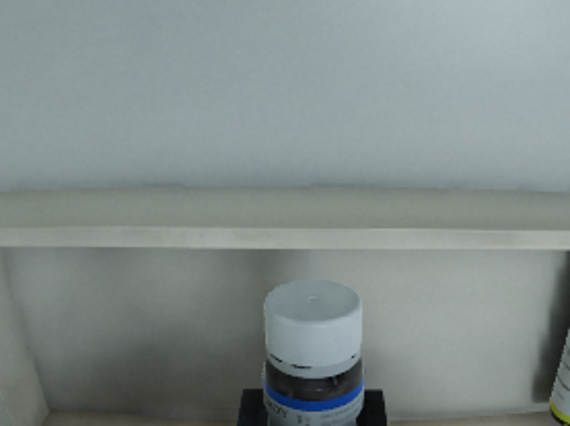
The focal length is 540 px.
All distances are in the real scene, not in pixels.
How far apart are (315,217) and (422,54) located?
58mm

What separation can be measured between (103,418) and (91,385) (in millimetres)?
14

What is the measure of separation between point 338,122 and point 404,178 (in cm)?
2.7

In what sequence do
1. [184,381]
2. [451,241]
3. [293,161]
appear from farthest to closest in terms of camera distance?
1. [184,381]
2. [293,161]
3. [451,241]

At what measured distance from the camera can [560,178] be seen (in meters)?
0.158

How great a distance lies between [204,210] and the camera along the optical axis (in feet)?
0.485

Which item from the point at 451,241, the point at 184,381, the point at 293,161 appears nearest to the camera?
the point at 451,241

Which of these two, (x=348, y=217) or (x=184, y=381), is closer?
(x=348, y=217)

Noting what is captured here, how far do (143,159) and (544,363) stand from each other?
0.160 m

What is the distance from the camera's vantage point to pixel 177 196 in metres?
0.157

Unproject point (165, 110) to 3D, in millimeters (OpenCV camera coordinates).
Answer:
(-36, -31, 158)

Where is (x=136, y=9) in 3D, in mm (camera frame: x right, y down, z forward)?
(-45, -61, 149)

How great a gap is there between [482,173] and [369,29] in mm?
56

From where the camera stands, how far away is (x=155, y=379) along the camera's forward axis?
0.189 m

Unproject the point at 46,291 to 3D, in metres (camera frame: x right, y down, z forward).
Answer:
(-0.087, 0.027, 0.180)

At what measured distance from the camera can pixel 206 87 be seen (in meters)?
0.155

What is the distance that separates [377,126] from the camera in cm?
15.7

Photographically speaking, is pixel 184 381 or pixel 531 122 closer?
pixel 531 122

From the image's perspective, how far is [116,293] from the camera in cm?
17.8

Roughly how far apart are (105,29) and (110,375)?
12.4cm

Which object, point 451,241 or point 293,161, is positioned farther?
point 293,161

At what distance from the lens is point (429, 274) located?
170 millimetres

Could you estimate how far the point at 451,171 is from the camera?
16.0 cm
